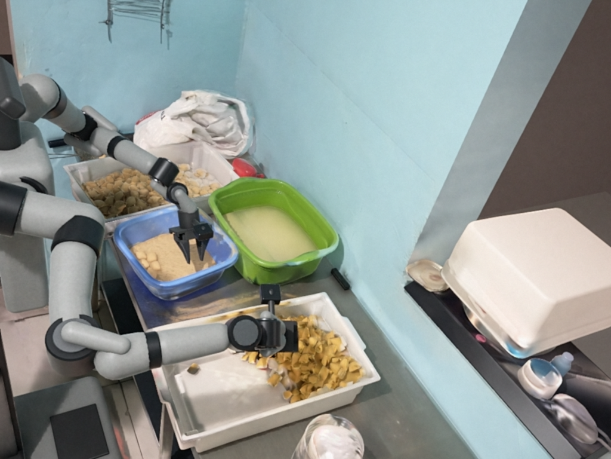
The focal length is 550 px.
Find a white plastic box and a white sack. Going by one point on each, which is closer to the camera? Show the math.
White plastic box: at (559, 276), depth ≈ 115.9 cm
White sack: at (206, 121), depth ≈ 195.3 cm
Comparison: 115.9 < 195.3
Closer to the camera: white plastic box
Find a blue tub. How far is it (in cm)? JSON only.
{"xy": [125, 232], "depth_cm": 155.0}
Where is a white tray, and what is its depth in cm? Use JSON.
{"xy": [244, 407], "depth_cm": 130.2}
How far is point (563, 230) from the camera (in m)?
1.302
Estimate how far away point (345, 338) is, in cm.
143.4
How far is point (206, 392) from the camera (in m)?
1.312
